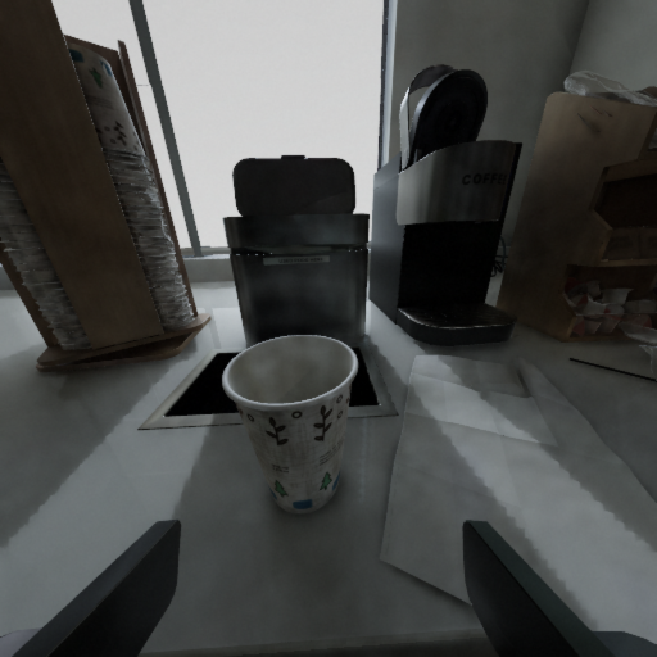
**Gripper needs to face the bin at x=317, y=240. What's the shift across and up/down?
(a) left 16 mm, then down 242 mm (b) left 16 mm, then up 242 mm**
(b) left 16 mm, then up 242 mm

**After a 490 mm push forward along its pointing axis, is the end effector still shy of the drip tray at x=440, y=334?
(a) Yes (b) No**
(b) No

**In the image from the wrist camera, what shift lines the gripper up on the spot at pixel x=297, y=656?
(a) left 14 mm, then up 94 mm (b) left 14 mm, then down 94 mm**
(b) left 14 mm, then down 94 mm

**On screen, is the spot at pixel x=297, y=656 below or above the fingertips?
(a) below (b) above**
(a) below

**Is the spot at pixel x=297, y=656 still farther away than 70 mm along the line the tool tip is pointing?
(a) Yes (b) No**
(b) No

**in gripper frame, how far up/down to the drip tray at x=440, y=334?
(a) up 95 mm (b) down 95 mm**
(a) up 95 mm

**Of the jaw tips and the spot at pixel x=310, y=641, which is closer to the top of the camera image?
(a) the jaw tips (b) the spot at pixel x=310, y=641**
(a) the jaw tips

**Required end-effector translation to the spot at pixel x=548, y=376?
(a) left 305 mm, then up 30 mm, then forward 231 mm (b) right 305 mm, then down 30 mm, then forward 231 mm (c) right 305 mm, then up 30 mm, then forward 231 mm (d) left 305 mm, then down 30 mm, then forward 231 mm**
(c) right 305 mm, then up 30 mm, then forward 231 mm

